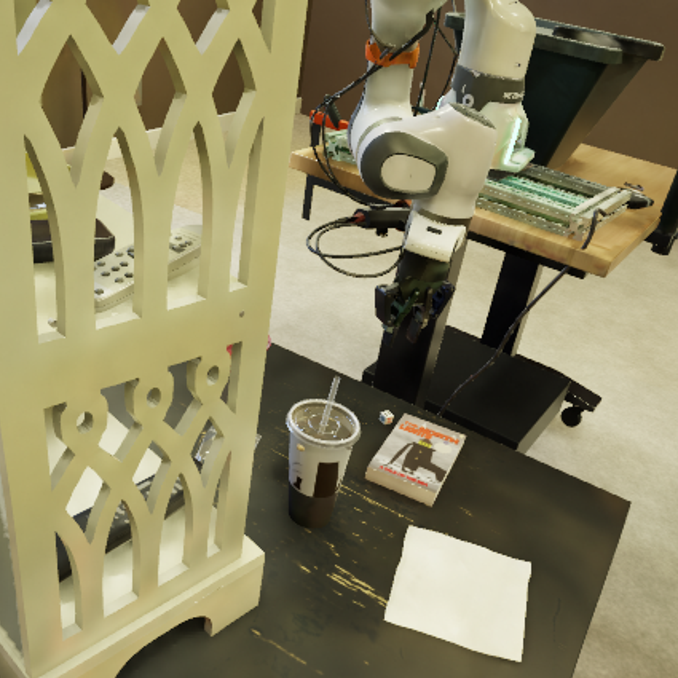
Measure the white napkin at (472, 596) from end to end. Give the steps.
Actual span ≈ 16.4 cm
Edges: (395, 571), (524, 613)
Span in the image = sqrt((524 - 395)^2 + (613 - 571)^2) = 136 px
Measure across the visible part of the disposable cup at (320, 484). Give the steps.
Actual span ≈ 6.7 cm
Edges: (288, 478), (339, 488)
Span in the image = sqrt((339 - 288)^2 + (488 - 478)^2) = 52 px
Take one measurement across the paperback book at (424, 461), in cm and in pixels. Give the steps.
Actual span ≈ 10.9 cm
Edges: (384, 441), (448, 473)
Span in the image = sqrt((448 - 384)^2 + (473 - 441)^2) = 72 px
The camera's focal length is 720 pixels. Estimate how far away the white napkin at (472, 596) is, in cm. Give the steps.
Distance = focal length * actual span / span in the image = 720 * 16.4 / 136 = 86.8 cm
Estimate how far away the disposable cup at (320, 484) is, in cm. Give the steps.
Distance = focal length * actual span / span in the image = 720 * 6.7 / 52 = 92.8 cm
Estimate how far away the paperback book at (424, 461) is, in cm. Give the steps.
Distance = focal length * actual span / span in the image = 720 * 10.9 / 72 = 109.0 cm
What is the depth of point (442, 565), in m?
0.933
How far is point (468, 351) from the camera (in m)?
1.934
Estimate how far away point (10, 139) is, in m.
0.388
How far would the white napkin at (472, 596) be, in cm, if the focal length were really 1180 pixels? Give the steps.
Distance = focal length * actual span / span in the image = 1180 * 16.4 / 136 = 142.3 cm
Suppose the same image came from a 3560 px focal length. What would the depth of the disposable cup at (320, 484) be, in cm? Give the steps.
Distance = focal length * actual span / span in the image = 3560 * 6.7 / 52 = 458.7 cm
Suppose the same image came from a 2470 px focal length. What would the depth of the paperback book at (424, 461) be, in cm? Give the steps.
Distance = focal length * actual span / span in the image = 2470 * 10.9 / 72 = 373.9 cm
